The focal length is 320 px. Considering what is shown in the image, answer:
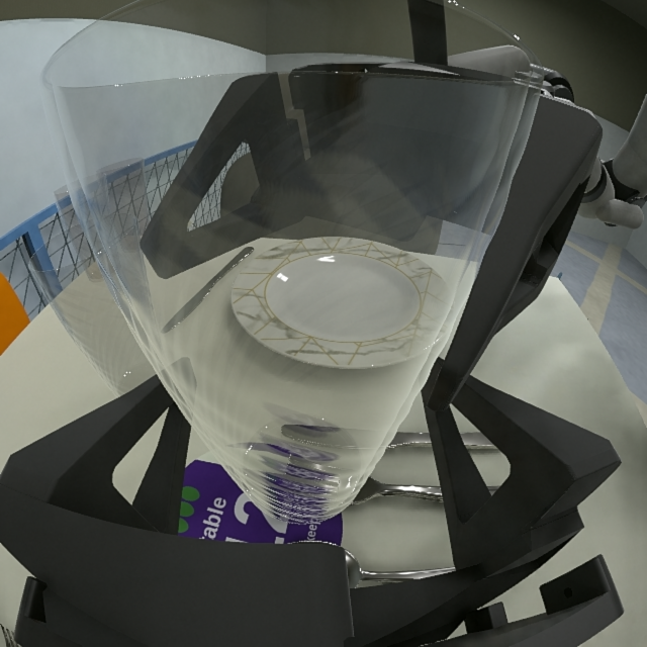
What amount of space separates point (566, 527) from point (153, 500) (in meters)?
0.119

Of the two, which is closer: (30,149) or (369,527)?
(369,527)

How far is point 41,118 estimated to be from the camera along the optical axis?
64.0cm

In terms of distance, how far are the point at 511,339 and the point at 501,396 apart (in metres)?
0.301

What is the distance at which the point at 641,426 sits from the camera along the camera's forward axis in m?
0.217

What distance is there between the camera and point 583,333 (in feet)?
1.109

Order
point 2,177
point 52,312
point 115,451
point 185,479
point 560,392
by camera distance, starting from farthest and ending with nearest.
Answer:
point 2,177 > point 52,312 > point 560,392 > point 185,479 > point 115,451

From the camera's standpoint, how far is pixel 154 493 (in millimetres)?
84

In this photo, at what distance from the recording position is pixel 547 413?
0.210ft

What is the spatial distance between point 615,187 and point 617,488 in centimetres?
35.5

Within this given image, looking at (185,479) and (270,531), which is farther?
(185,479)

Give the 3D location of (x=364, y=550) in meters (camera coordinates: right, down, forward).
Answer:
(0.026, 0.144, 0.167)

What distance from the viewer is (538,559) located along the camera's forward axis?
0.063 m

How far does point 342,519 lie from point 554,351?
1.003 feet

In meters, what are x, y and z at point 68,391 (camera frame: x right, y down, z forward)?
(-0.256, 0.068, 0.245)

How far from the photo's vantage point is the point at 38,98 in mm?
587

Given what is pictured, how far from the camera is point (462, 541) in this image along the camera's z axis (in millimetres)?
79
